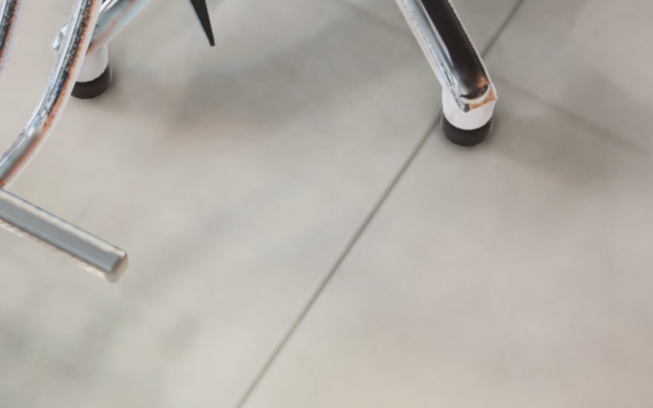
Distance of point (x=469, y=131) from the lens in m? -> 1.73
Camera distance of point (x=42, y=129) in m? -> 1.49
How far is point (x=422, y=42) from me, looking through this camera in m? -> 1.71
Figure out whether point (x=31, y=141) or point (x=100, y=62) is nearer the camera. -> point (x=31, y=141)
From the camera's point of view, is point (x=471, y=98) more than 0.7 m away? (Y/N) -> Y
What's the z-distance of point (x=460, y=113) from the camera in m? -> 1.70
